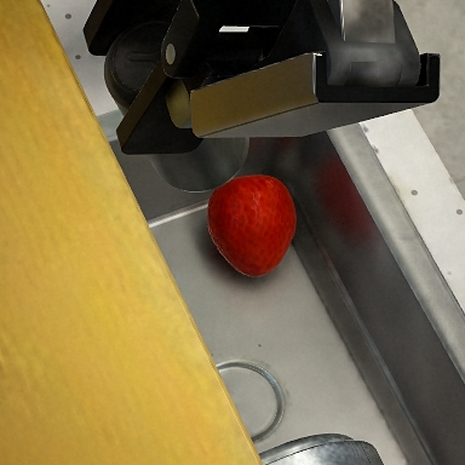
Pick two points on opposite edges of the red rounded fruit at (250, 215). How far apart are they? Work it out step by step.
True size: about 4.7 cm
Opposite edges: (244, 176), (261, 276)
Apparent size = sqrt((261 - 244)^2 + (276 - 176)^2) = 101 px
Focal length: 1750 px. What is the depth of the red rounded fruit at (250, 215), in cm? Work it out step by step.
Distance from the camera = focal length * true size / apparent size = 1750 * 4.7 / 101 = 81.4 cm
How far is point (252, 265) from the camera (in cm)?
80.7
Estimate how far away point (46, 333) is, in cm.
26.5
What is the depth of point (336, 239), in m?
0.814
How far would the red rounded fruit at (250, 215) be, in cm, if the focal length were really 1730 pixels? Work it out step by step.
Distance from the camera = focal length * true size / apparent size = 1730 * 4.7 / 101 = 80.5 cm
